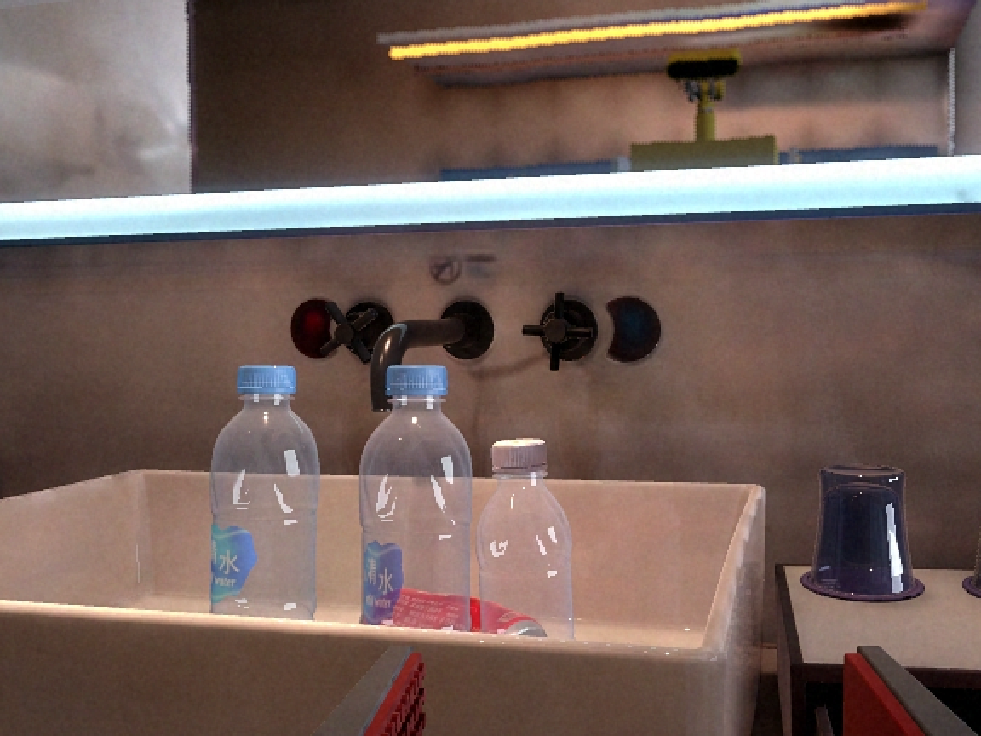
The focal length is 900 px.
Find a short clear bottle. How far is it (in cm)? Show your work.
Pixel: (537, 588)
Opposite edges: (477, 558), (570, 554)
Apparent size = √((570 - 477)² + (558 - 554)²) = 93 px
Real size ≈ 5.2 cm
Depth = focal length × real size / apparent size = 900 × 5.2 / 93 = 50.3 cm
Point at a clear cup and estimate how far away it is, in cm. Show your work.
Pixel: (857, 529)
Opposite edges: (861, 465), (861, 595)
Apparent size = 595 - 465 = 130 px
Real size ≈ 9.9 cm
Depth = focal length × real size / apparent size = 900 × 9.9 / 130 = 68.5 cm
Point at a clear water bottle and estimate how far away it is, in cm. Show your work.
Pixel: (428, 462)
Opposite edges: (359, 513), (471, 513)
Apparent size = 471 - 359 = 112 px
Real size ≈ 5.9 cm
Depth = focal length × real size / apparent size = 900 × 5.9 / 112 = 47.4 cm
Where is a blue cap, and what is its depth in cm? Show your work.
Pixel: (413, 377)
Opposite edges: (387, 379), (445, 379)
Apparent size = 445 - 387 = 58 px
Real size ≈ 3.1 cm
Depth = focal length × real size / apparent size = 900 × 3.1 / 58 = 48.1 cm
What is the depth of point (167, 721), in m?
0.416
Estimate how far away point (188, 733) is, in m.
0.414
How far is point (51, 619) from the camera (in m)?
0.428
